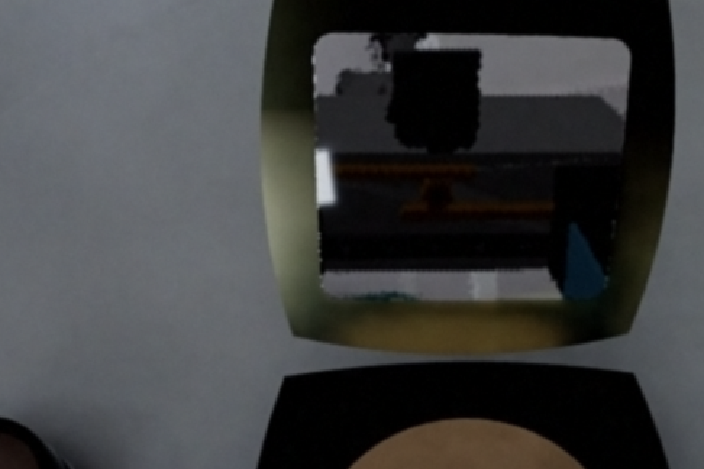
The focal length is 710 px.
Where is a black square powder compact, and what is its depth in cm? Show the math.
Position in the image: (446, 138)
Edges: (260, 157), (671, 157)
Size in the image = 671 - 260 = 411 px
Physical size ~ 6.5 cm
Depth = focal length * physical size / size in the image = 710 * 6.5 / 411 = 11.2 cm
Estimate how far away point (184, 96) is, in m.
0.287
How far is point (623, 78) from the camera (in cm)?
10.4
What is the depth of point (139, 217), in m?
0.232
